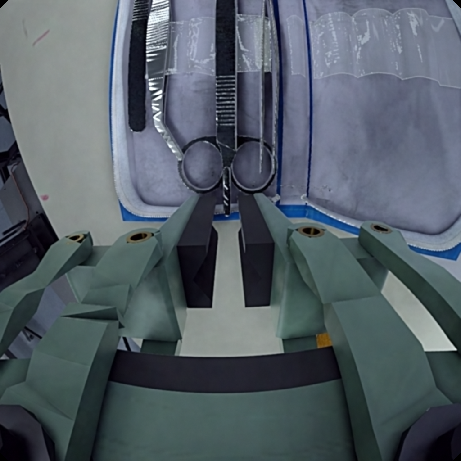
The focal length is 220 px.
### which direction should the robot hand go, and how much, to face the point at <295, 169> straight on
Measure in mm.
Right 32 mm; up 23 mm

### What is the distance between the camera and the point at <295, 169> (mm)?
100 mm

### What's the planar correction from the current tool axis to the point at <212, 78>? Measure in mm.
Left 6 mm; up 65 mm

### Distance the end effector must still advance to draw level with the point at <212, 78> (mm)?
6 mm

